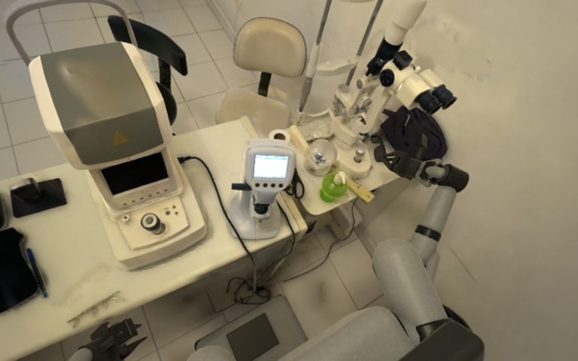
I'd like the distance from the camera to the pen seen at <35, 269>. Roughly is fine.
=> 82 cm
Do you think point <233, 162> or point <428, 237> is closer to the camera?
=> point <428, 237>
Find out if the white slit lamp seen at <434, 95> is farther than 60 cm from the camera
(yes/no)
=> yes
